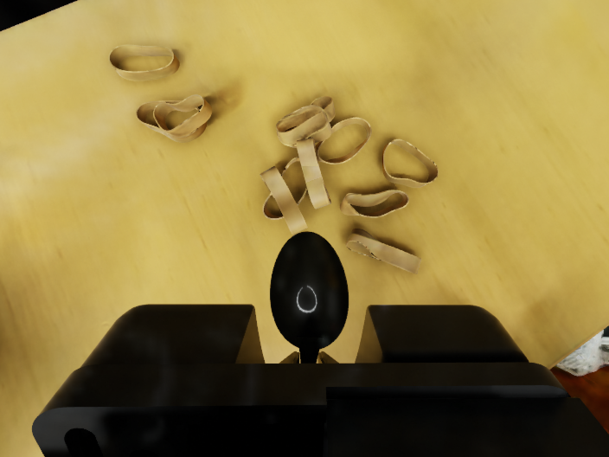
Compute the depth of the brown rubber band @ column 121, row 49 in camera coordinates. Measure in inches. Reply in plain English. I'd estimate 9.9 inches.
Would you say the flattened rubber band @ column 276, row 190 or the black spoon @ column 306, row 259 is farther from the camera? Reply in plain English. That would be the flattened rubber band.
What's the camera depth reading for the oval rubber band @ column 337, row 160? Measure in inches. Reply in plain English. Somewhere near 9.6 inches.
Compute the depth of the spot at column 368, row 228 in camera coordinates. Measure in inches. Reply in plain English. Looks like 9.6 inches.
Depth reading at the spot at column 178, row 193? Measure in inches. Reply in plain English. Its depth is about 9.8 inches.
